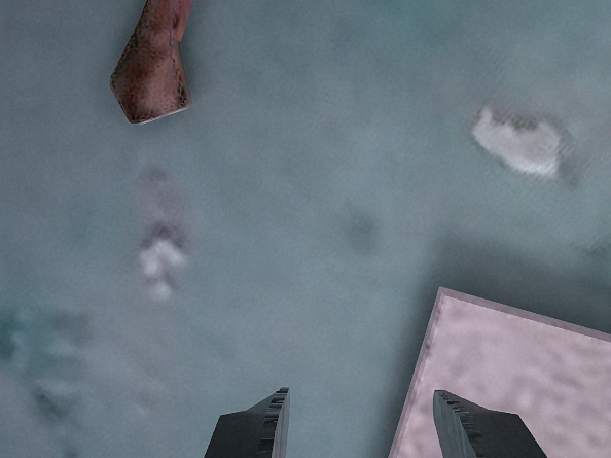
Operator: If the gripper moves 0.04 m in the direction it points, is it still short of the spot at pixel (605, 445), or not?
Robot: no
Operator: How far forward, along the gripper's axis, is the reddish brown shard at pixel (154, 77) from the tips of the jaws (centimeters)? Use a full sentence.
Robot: The axial distance from the jaws to the reddish brown shard at pixel (154, 77) is 2.6 cm.
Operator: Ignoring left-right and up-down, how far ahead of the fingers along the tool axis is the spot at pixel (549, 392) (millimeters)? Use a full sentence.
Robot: The axial distance from the jaws to the spot at pixel (549, 392) is 22 mm.
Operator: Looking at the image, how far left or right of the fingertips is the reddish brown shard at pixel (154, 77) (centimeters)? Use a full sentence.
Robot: The side offset from the fingertips to the reddish brown shard at pixel (154, 77) works out to 5.6 cm to the left.
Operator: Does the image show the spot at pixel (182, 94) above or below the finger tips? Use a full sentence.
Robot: In the image, the spot at pixel (182, 94) is above the finger tips.
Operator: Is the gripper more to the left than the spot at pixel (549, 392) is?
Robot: yes
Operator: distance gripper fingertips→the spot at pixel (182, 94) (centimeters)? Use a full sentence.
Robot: From the end effector fingertips to the spot at pixel (182, 94) it is 9.5 cm.
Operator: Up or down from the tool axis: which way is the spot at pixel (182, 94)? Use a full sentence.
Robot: For pointing at the spot at pixel (182, 94), the required vertical shift in the end effector's frame is up.
